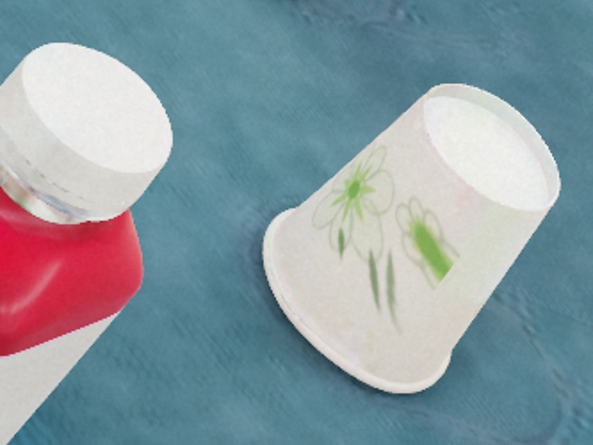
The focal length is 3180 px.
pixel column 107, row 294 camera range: 30.3 inches
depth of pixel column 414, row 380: 41.6 inches
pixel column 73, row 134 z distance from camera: 28.9 inches
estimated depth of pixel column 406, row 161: 40.0 inches
